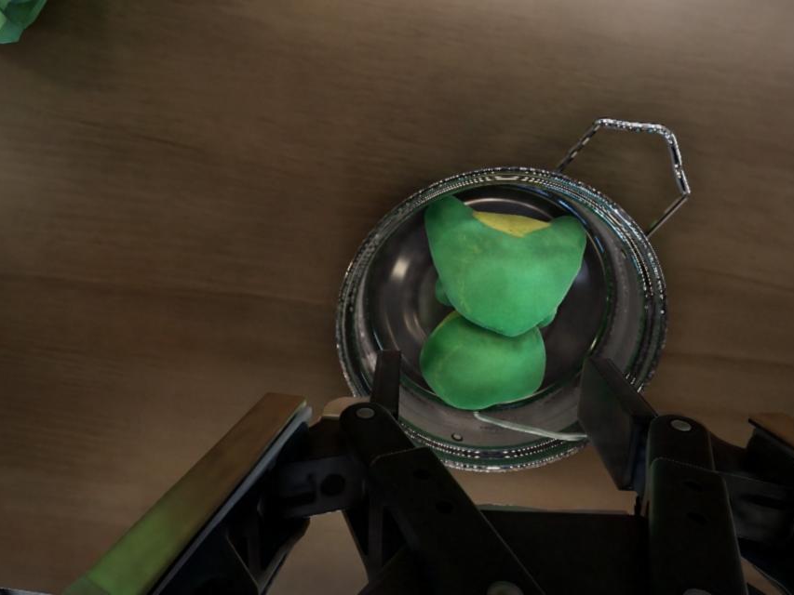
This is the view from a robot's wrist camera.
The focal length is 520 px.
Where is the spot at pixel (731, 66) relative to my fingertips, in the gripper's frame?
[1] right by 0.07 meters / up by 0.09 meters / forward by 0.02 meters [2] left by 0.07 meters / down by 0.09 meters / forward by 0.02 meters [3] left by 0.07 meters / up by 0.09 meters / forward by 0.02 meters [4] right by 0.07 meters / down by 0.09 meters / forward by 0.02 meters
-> 1
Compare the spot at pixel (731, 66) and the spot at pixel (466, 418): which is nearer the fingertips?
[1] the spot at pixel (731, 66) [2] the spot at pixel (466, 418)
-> 2
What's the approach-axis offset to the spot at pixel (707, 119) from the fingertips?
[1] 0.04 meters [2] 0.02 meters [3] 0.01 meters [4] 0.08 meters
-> 2
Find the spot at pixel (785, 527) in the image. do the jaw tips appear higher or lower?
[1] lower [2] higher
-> 2
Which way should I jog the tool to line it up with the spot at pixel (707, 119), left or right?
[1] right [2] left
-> 1
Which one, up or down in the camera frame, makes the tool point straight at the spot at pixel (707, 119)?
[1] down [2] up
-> 2
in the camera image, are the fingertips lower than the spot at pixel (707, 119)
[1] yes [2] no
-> 1
